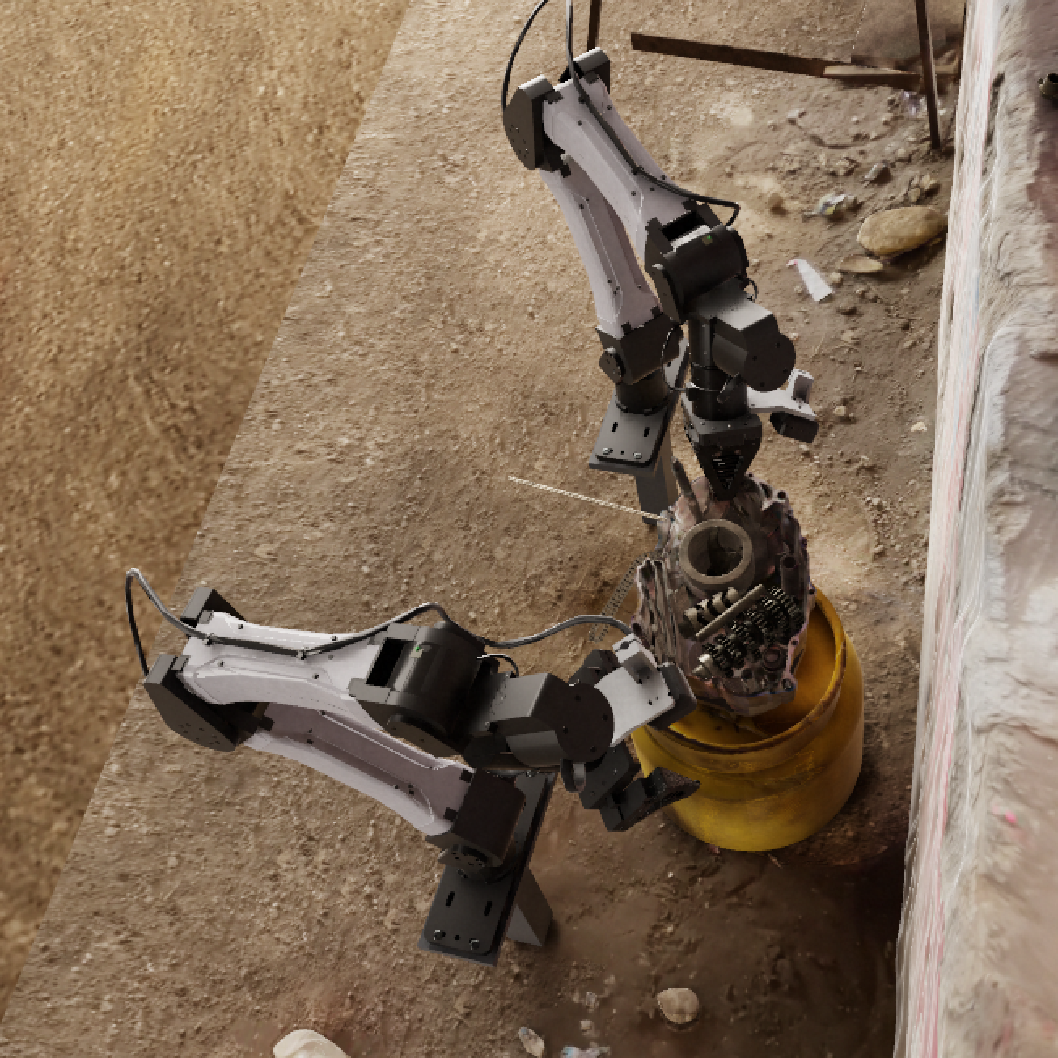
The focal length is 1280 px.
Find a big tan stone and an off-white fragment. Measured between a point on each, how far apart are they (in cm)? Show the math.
Big tan stone: pixel (882, 235), depth ~ 193.8 cm
Off-white fragment: pixel (296, 1053), depth ~ 143.9 cm
Gap in the image plane ~ 130.8 cm
Depth gap = 193.8 - 143.9 = 49.9 cm
Straight-line distance = sqrt(gap in the image plane**2 + depth gap**2) = sqrt(130.8**2 + 49.9**2) = 140.0 cm
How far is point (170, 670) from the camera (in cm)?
100.0
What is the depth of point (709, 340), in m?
1.228
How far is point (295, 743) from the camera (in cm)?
109.3
